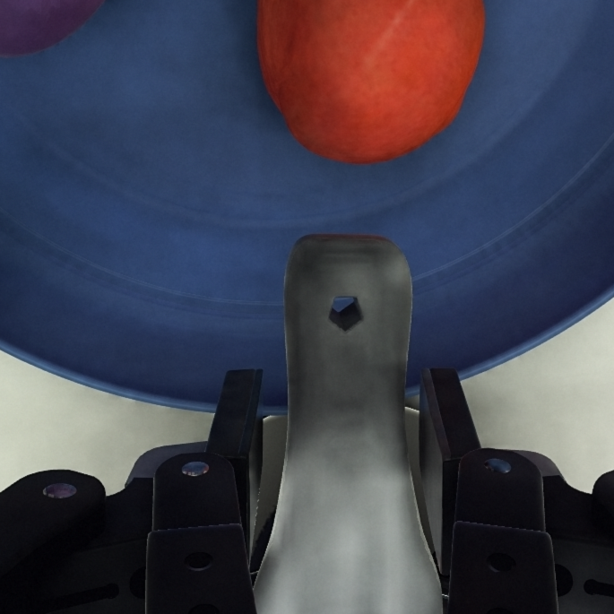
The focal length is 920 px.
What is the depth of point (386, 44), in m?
0.180
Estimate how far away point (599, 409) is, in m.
0.270
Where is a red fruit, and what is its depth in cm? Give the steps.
Position in the image: (385, 85)
Opposite edges: (257, 44), (482, 44)
Span in the image = 482 - 257 = 225 px
Real span ~ 4.8 cm
Depth = focal length * real span / span in the image = 920 * 4.8 / 225 = 19.6 cm
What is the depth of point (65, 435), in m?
0.275
